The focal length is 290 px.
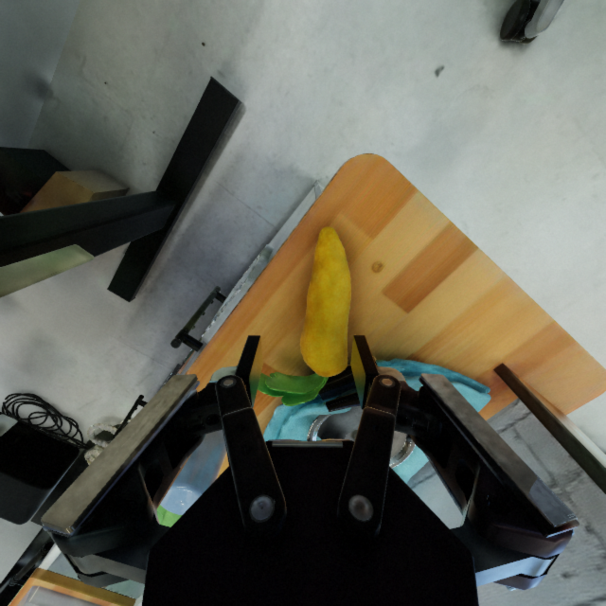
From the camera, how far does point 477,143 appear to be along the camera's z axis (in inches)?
26.14

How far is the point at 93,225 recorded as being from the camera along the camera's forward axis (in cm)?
42.9

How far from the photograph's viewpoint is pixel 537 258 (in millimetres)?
777

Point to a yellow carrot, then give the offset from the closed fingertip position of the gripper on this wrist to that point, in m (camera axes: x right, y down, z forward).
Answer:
(325, 290), offset (0.012, -0.033, 0.008)

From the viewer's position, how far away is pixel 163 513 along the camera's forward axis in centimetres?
44.7

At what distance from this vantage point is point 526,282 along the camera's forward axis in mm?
808

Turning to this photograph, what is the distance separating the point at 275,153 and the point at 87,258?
55.8 centimetres

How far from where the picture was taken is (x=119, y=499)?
0.08m

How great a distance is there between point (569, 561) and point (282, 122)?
30.61 inches

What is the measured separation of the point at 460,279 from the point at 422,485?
211 millimetres

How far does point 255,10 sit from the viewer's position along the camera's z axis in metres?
0.57

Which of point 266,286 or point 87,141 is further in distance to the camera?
point 87,141

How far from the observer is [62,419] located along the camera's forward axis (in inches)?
42.86

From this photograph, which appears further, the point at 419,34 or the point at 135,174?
the point at 135,174

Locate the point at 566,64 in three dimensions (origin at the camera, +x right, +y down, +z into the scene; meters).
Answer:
(0.553, -0.500, 0.599)

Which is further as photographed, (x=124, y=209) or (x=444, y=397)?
(x=124, y=209)

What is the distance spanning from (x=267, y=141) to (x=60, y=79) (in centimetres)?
46.8

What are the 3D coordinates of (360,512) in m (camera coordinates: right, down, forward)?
(0.015, 0.054, 0.073)
